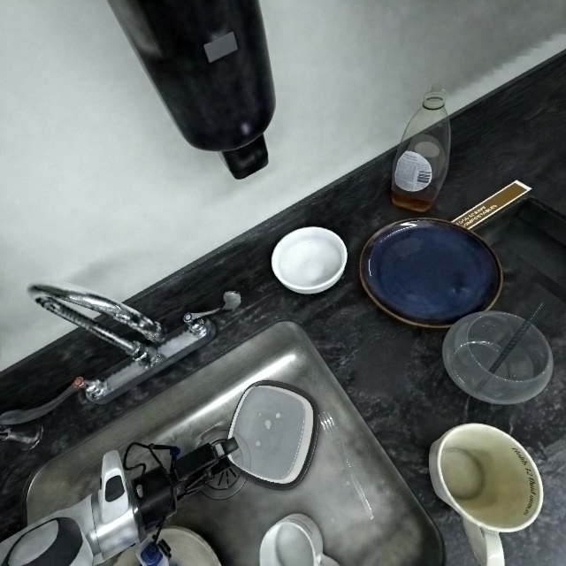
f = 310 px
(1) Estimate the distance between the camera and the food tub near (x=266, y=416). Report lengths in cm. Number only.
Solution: 56.3
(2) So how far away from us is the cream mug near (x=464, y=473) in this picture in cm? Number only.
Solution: 39.2
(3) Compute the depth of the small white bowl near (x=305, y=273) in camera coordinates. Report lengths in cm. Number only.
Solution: 59.2
